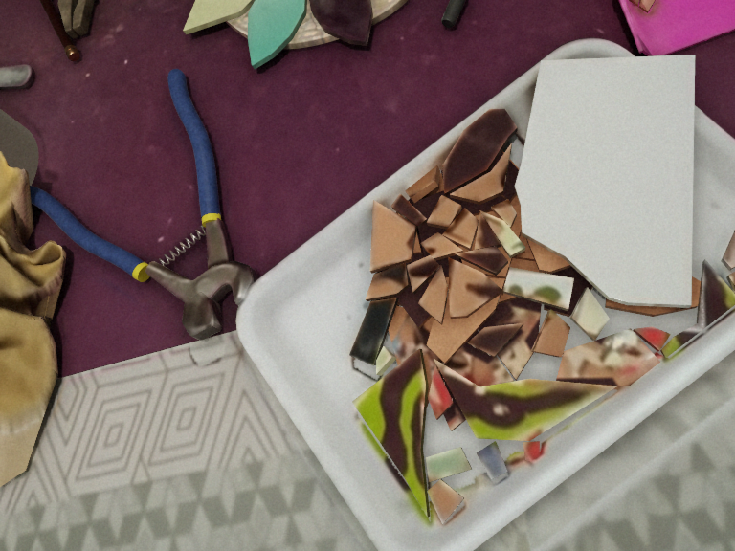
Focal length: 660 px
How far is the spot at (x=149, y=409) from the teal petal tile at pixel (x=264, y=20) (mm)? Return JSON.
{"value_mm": 285}
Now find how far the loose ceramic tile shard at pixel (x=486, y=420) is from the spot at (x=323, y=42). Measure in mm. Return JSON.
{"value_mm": 288}
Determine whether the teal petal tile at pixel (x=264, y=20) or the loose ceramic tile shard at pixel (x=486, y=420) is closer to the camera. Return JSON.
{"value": "loose ceramic tile shard"}
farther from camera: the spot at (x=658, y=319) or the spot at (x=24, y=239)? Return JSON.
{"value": "spot at (x=24, y=239)"}
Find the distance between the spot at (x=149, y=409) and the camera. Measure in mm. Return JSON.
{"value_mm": 421}
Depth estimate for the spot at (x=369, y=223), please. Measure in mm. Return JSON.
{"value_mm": 411}
